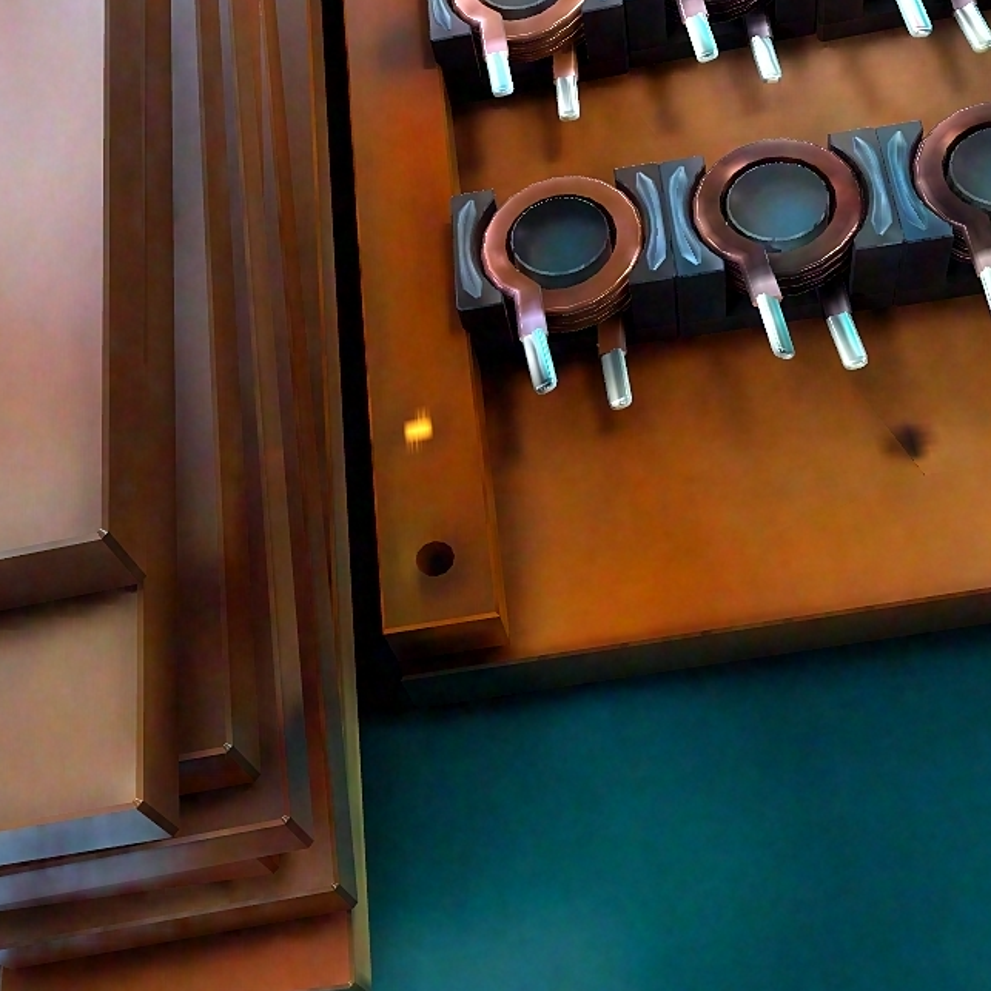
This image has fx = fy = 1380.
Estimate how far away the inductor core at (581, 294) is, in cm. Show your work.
True size ≈ 3.3 cm
Opposite edges: (457, 313), (676, 280)
Apparent size = √((676 − 457)² + (313 − 280)²) = 221 px
Distance = focal length × true size ÷ apparent size = 1380 × 3.3 ÷ 221 = 20.6 cm
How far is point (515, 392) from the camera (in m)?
0.216
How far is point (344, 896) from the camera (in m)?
0.168
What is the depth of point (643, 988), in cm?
18.4
